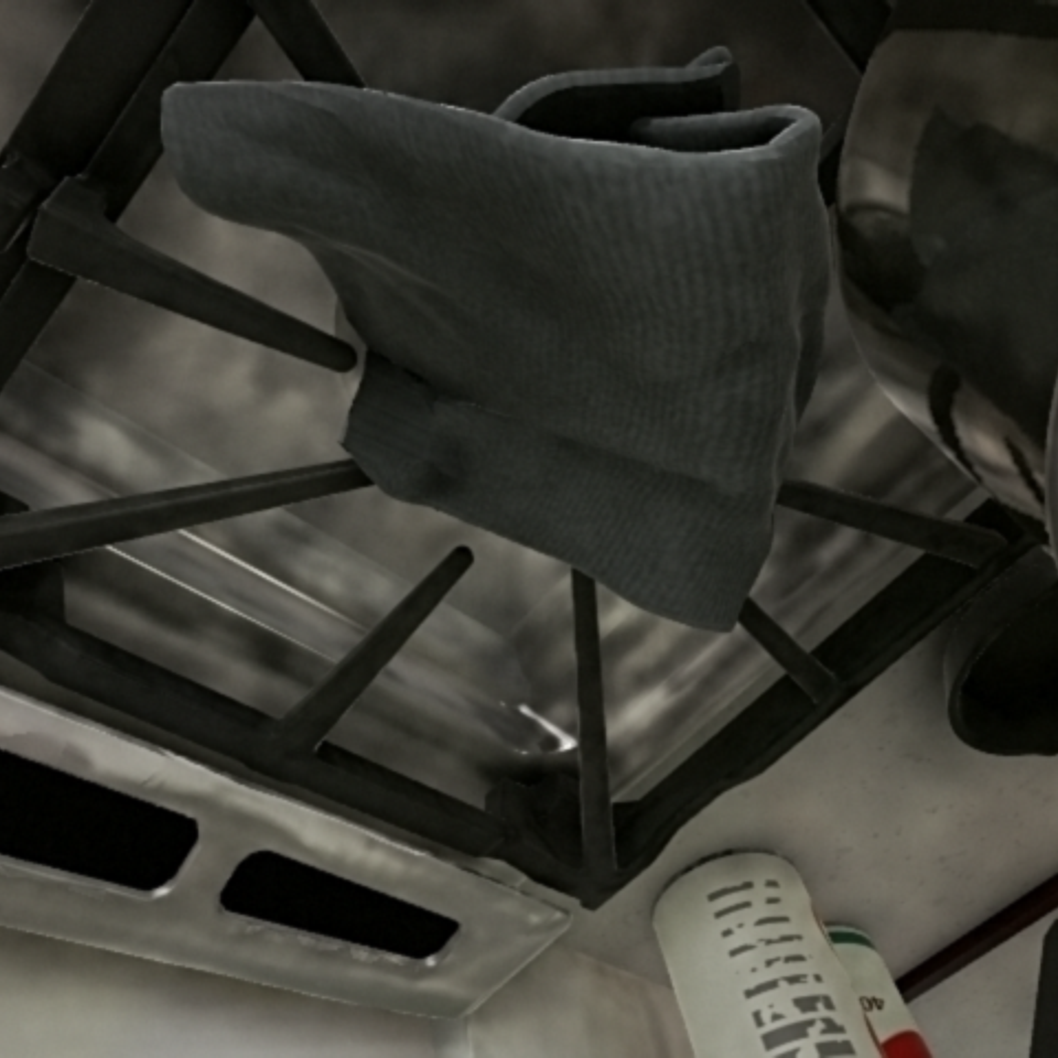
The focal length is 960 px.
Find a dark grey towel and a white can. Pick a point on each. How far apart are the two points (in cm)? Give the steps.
Dark grey towel: at (565, 366), depth ≈ 18.7 cm
White can: at (776, 977), depth ≈ 38.7 cm
Gap across the image ≈ 23.1 cm
Depth gap = 38.7 − 18.7 = 20.0 cm
Distance = √(gap across the image² + depth gap²) = √(23.1² + 20.0²) = 30.6 cm
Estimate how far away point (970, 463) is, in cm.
19.6
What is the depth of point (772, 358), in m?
0.173
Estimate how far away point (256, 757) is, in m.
0.292
